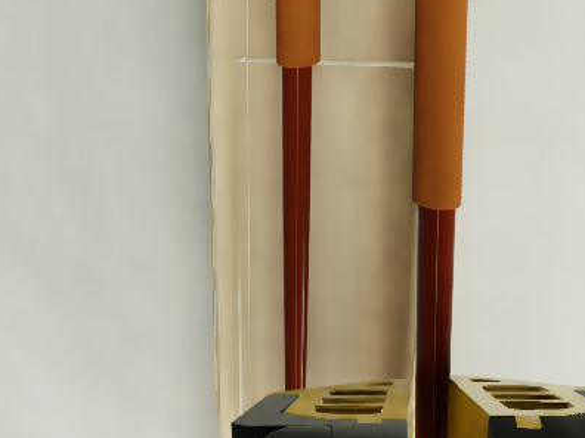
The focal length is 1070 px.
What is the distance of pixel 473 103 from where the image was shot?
26.2 centimetres

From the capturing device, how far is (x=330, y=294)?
0.929ft

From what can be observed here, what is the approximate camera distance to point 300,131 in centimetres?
25.8

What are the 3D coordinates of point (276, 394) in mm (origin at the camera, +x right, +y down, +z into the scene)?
(-3, 31, 188)

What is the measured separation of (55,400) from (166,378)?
3.2cm

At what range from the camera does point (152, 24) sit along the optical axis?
25.9 cm

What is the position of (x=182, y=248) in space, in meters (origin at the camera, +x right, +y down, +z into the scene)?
(-0.028, 0.008, 0.283)

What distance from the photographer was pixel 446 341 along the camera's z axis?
0.203 metres

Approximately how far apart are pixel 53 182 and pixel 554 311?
0.136m

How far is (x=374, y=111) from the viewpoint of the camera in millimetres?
262

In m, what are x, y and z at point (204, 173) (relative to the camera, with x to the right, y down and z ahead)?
(-0.022, -0.011, 0.274)

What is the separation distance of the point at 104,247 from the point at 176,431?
2.36 inches

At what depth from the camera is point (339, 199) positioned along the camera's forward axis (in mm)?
272

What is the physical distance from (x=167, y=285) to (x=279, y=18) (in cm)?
8.1

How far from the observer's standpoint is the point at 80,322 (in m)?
0.293

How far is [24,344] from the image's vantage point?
11.70 inches

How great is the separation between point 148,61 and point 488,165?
0.088 metres

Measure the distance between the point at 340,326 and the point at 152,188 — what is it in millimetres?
62
